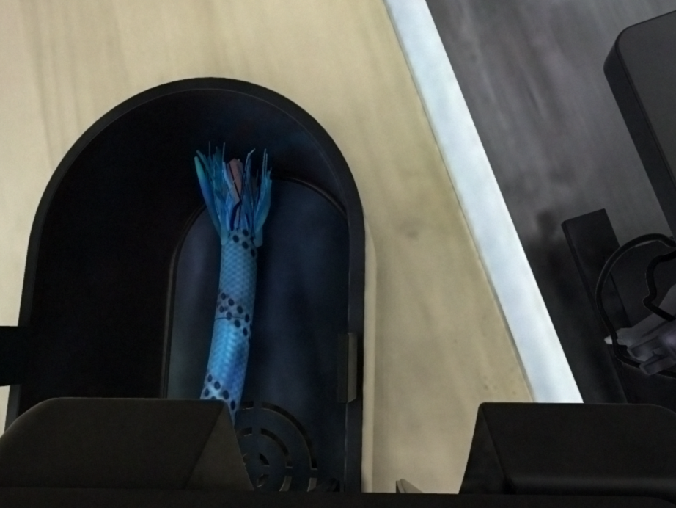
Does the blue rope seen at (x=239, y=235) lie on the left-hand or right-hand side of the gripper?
left
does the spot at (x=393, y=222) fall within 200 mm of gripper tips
Yes.
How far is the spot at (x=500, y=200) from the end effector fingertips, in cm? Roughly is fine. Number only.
14
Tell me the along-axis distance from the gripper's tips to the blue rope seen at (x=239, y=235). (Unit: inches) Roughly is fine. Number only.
2
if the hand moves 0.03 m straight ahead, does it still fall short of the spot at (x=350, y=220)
No.
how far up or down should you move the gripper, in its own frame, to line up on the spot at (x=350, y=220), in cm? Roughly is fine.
8 up
